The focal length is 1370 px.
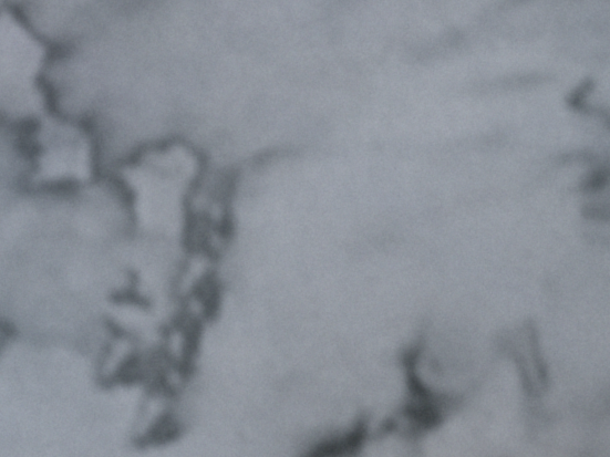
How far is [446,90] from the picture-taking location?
0.818 feet

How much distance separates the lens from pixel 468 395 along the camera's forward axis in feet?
0.777

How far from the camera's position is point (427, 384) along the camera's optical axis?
23.6cm

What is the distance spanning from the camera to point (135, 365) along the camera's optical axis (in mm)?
225

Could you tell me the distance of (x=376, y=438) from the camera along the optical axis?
23.1 centimetres

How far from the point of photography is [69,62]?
0.770 ft

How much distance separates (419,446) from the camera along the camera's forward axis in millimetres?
233

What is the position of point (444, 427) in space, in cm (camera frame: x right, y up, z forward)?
(2.3, -3.4, 23.5)

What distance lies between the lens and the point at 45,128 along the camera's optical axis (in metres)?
0.231

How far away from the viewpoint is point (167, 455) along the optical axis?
0.732 ft

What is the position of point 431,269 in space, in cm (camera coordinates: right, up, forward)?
(2.2, -0.7, 24.1)
